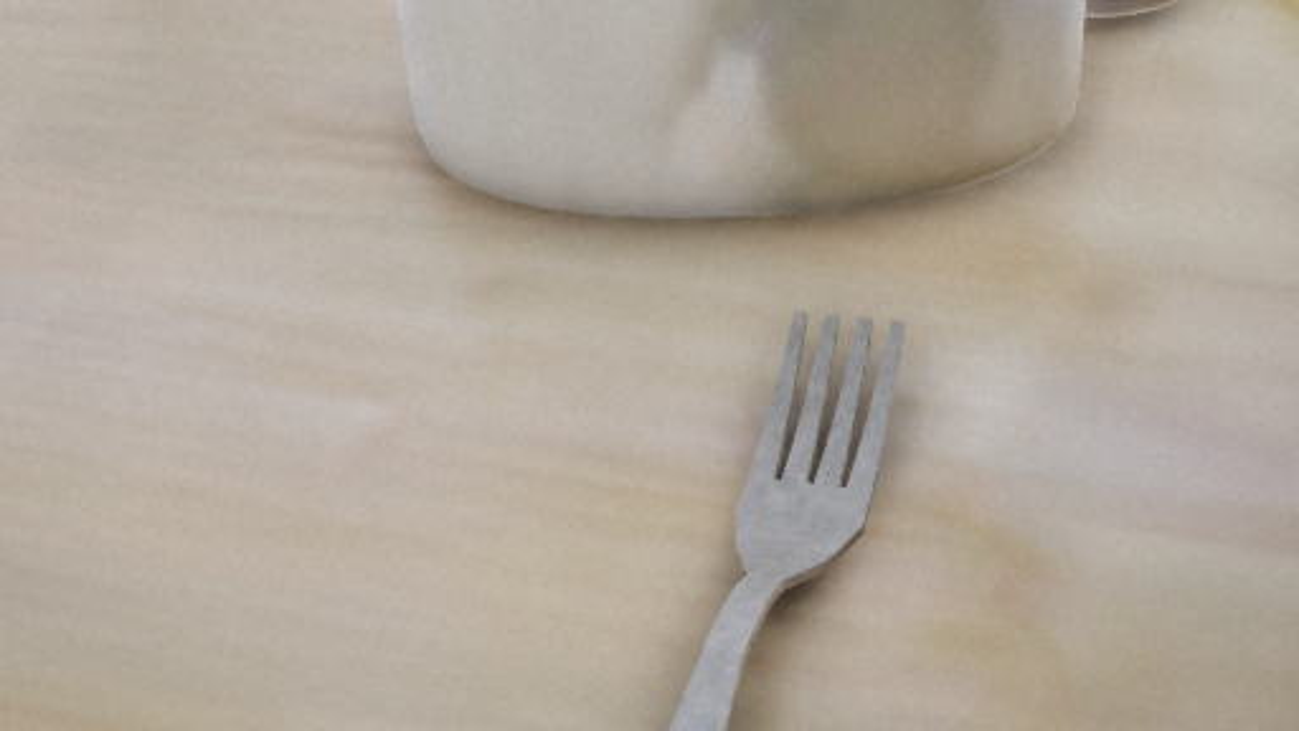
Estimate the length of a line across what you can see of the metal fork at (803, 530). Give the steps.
Real size: about 2.4 cm
Edge pixels: (735, 510), (852, 545)
Size in the image = sqrt((852 - 735)^2 + (545 - 510)^2) = 122 px
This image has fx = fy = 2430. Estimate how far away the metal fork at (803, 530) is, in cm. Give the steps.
Distance = focal length * real size / size in the image = 2430 * 2.4 / 122 = 47.8 cm
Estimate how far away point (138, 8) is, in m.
0.626
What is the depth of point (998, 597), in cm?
43.2
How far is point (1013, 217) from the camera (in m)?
0.516
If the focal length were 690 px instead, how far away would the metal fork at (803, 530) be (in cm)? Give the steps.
Distance = focal length * real size / size in the image = 690 * 2.4 / 122 = 13.6 cm
